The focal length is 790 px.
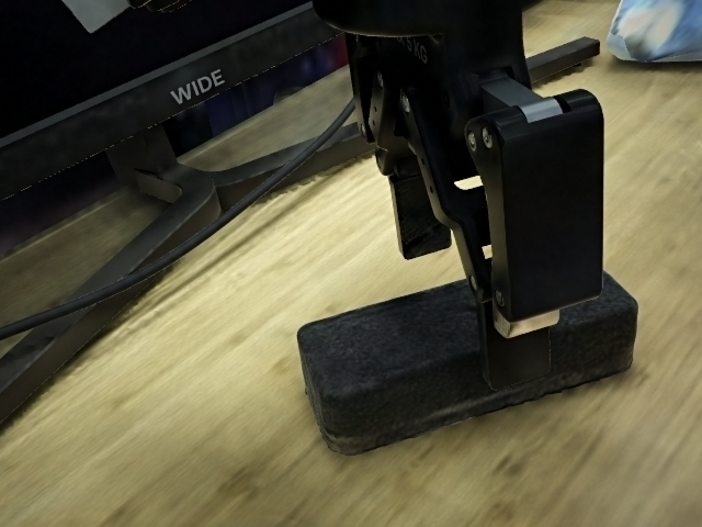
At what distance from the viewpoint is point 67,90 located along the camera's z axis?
1.228ft

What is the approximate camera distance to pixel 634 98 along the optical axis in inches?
20.24

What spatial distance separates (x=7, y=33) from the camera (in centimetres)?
35.2

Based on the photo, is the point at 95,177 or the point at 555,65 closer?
the point at 555,65

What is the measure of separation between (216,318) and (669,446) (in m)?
0.205

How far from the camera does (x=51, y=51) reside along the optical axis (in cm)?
36.7

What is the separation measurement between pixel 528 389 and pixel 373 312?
6.6 cm

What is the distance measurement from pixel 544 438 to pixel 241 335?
14.5 centimetres

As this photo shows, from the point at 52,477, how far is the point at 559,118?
0.235 m

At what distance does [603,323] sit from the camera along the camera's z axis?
0.295 m

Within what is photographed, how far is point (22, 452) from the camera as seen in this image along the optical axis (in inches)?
12.52

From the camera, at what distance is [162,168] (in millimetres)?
480

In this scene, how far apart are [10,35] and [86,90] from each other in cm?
4.2

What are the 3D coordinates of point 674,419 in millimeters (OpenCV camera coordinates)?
(116, 56, 287)

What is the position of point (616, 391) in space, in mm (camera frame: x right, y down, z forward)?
(101, 49, 302)

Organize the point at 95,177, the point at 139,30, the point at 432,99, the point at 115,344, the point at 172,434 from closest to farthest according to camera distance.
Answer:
the point at 432,99 < the point at 172,434 < the point at 115,344 < the point at 139,30 < the point at 95,177

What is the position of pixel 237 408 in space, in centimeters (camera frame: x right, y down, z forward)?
(-4.7, 6.0, 32.3)

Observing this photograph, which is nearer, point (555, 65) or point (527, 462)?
point (527, 462)

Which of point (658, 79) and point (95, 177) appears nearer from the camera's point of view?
point (658, 79)

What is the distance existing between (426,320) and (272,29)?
0.228 metres

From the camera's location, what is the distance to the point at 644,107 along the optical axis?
1.645ft

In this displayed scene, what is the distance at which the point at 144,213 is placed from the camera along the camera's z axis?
1.565ft

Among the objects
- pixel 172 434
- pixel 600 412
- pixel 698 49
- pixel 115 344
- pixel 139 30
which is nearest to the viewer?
pixel 600 412
